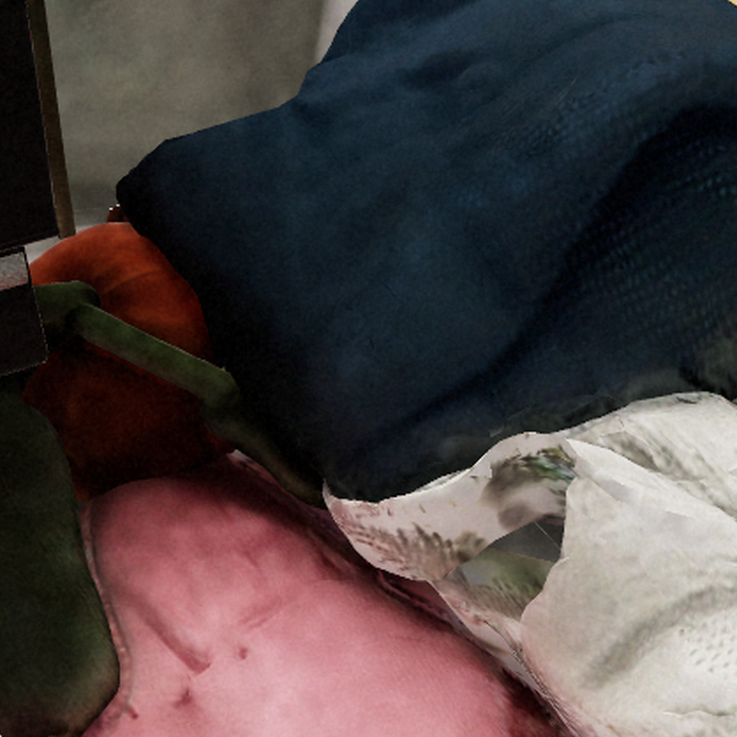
[request] For this image, determine the depth of the dark blue cloth at pixel (443,284). Use a full sentence.
[reply] The dark blue cloth at pixel (443,284) sits 0.288 m from the camera.
[request] how about the spot at (131,378), is it farther than 0.2 m from the camera
[reply] yes
[request] From the camera, how far is the white cloth at pixel (690,621)? Use a full sentence.
[reply] Relative to the camera, the white cloth at pixel (690,621) sits at a depth of 0.280 m.
[request] What's the distance from my viewpoint to the spot at (732,217)? Use a full sentence.
[reply] The depth of the spot at (732,217) is 0.303 m.
[request] In three-dimensional space, how far apart are the dark blue cloth at pixel (443,284) and the white cloth at pixel (690,621)? Use a full sentence.
[reply] The dark blue cloth at pixel (443,284) and the white cloth at pixel (690,621) are 0.097 m apart.
[request] Range to the spot at (730,603)? Use a full sentence.
[reply] The distance from the camera to the spot at (730,603) is 0.285 m.
[request] At what distance from the camera does the spot at (323,106) appear? Use a full sentence.
[reply] The scene depth at the spot at (323,106) is 0.362 m.
[request] Relative to the camera, is the spot at (314,237) nearer than the spot at (559,454)?
[reply] no
